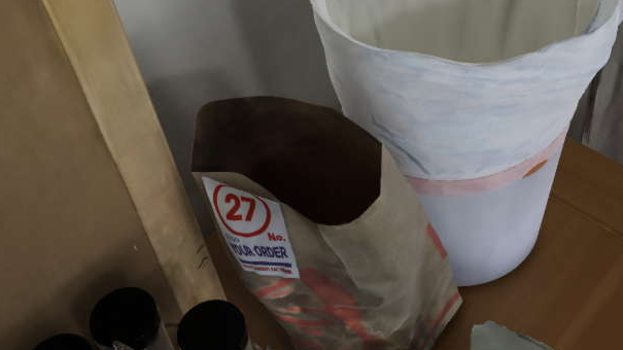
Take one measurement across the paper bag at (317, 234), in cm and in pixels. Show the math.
Actual size ≈ 14.8 cm
Edge pixels: (239, 277), (409, 184)
Size in the image = √((409 - 239)² + (277 - 184)²) = 194 px
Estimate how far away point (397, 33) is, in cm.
84.5
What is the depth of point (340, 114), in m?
0.634
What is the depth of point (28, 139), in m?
0.548
